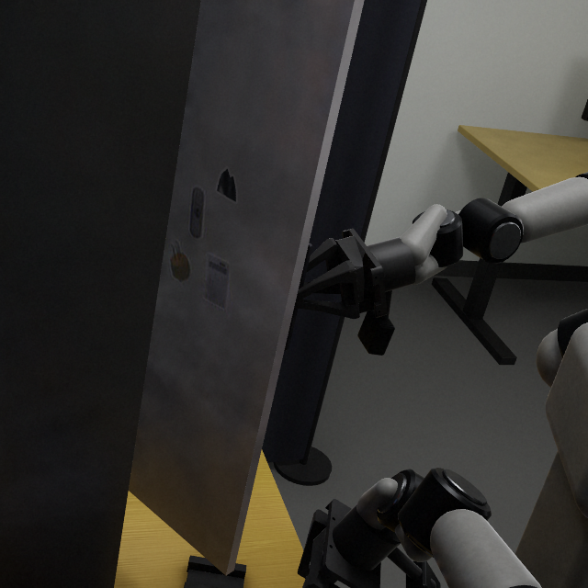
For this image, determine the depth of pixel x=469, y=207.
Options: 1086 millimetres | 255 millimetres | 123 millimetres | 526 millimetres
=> 1086 millimetres
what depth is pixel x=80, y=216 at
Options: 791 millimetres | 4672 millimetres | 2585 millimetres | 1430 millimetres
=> 791 millimetres
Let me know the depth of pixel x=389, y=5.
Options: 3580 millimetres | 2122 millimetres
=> 2122 millimetres
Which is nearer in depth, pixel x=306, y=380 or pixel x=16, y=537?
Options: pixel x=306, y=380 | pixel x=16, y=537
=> pixel x=16, y=537
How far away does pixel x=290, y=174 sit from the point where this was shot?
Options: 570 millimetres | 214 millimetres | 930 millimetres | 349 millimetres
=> 930 millimetres
